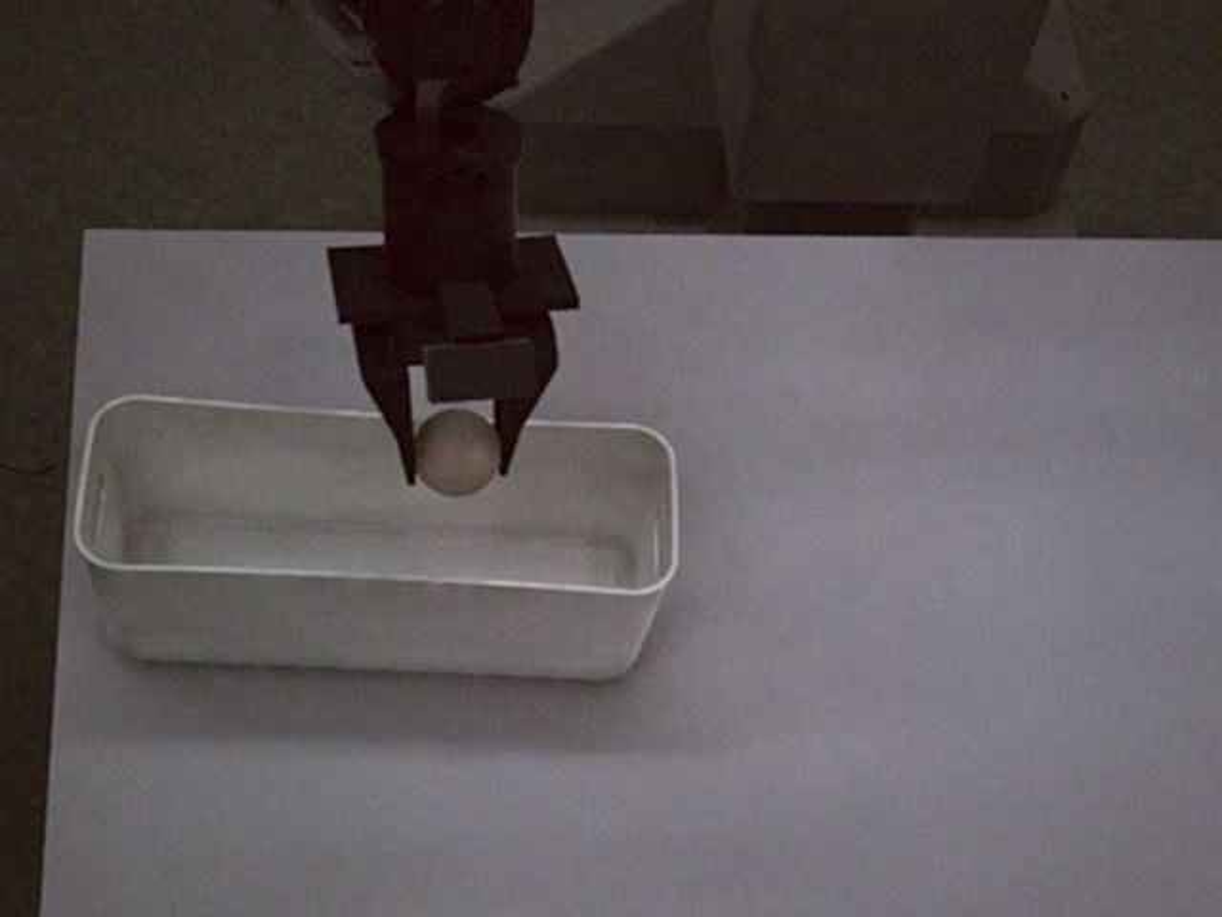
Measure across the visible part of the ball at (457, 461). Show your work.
True size: about 3.9 cm
Opposite edges: (457, 408), (457, 496)
Size in pixels = 496 - 408 = 88 px
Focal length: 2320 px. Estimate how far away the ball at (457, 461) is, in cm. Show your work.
Distance from the camera = focal length * true size / size in pixels = 2320 * 3.9 / 88 = 102.8 cm
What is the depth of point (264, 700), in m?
1.116
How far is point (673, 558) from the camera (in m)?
1.083
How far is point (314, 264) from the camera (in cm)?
127.3
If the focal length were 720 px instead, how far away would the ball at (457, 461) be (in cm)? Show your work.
Distance from the camera = focal length * true size / size in pixels = 720 * 3.9 / 88 = 31.9 cm
